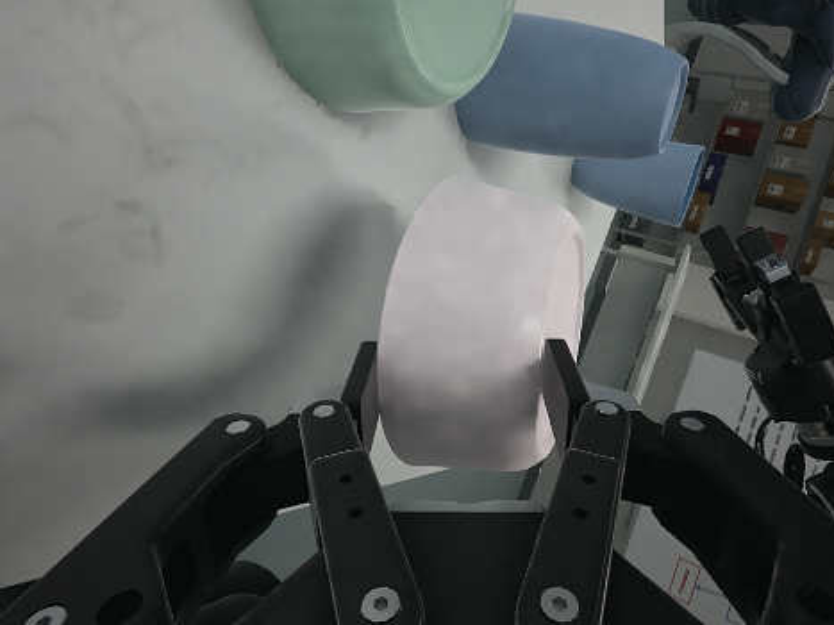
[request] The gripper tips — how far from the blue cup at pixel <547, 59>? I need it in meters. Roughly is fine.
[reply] about 0.17 meters
